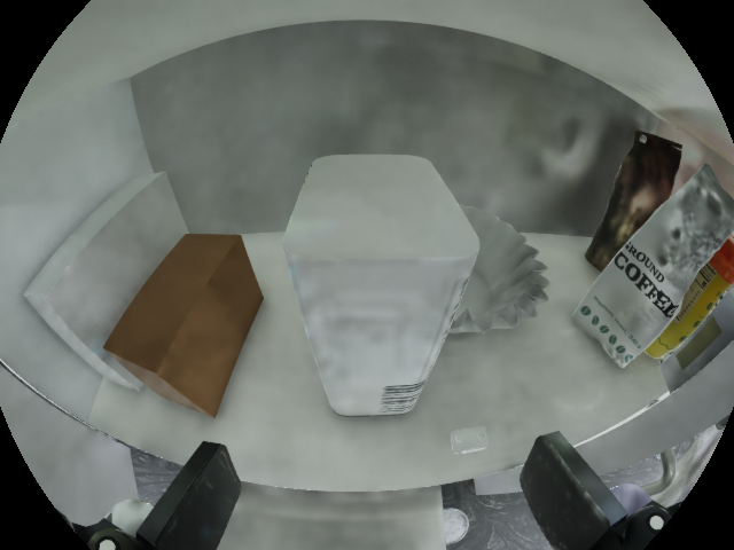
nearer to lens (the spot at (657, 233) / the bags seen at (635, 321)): the spot at (657, 233)
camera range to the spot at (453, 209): 9.5 cm
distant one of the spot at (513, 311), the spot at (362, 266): the spot at (513, 311)
